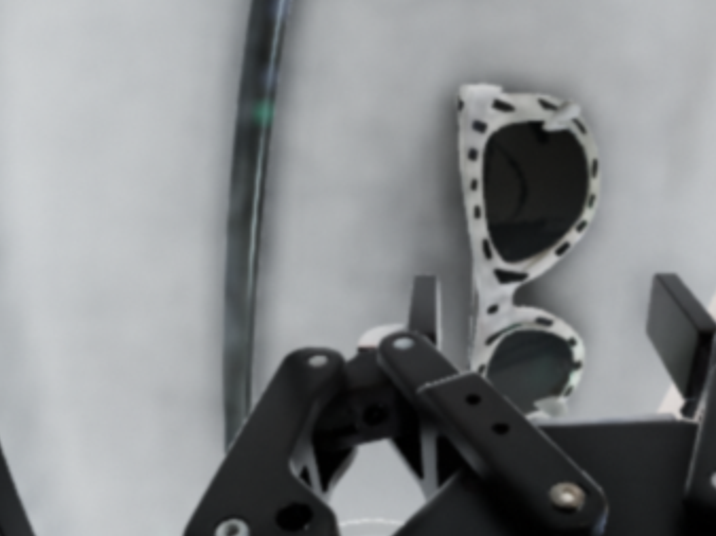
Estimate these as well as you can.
Let me know the depth of the spotted sunglasses at (520, 159). In millimetres, please. 150 mm
Now find how far the spotted sunglasses at (520, 159) is from pixel (64, 318). In millimetres, please. 179 mm
Where along the depth axis is pixel (231, 295), counting from the camera? In millimetres, please. 180 mm
What is the distance between the camera and pixel (477, 90)? In millimetres, please. 144 mm
What's the difference between how far pixel (558, 115) is and how far pixel (270, 399) is from the camera? In millimetres, please. 42 mm
